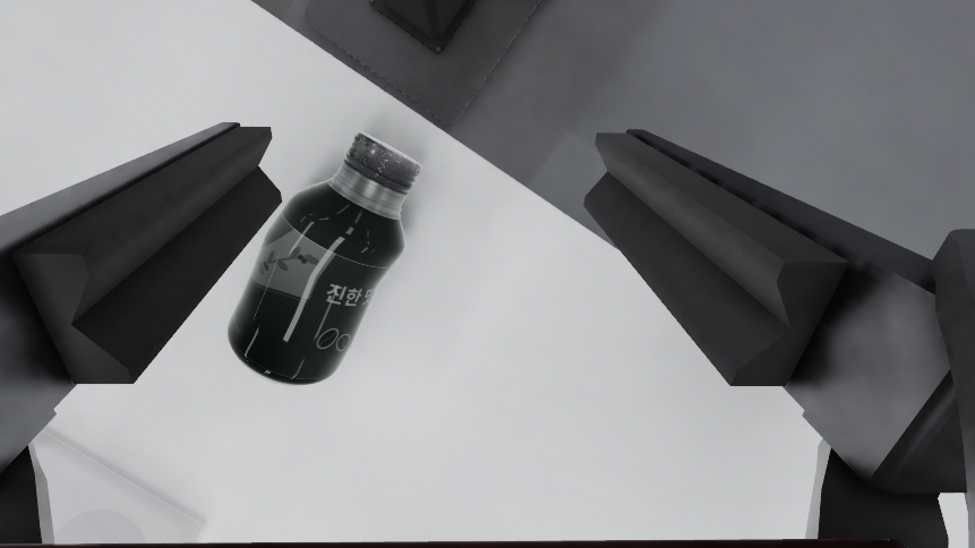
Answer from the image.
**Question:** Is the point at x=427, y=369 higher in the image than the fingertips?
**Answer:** no

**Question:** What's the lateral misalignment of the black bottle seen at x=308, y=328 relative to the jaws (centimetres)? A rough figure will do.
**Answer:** left 6

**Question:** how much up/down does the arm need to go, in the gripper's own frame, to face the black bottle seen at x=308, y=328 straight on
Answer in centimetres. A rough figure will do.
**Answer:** down 10

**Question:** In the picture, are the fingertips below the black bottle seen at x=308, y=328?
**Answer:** no

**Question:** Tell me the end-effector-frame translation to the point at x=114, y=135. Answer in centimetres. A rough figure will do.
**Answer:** left 20, then down 3, then forward 15

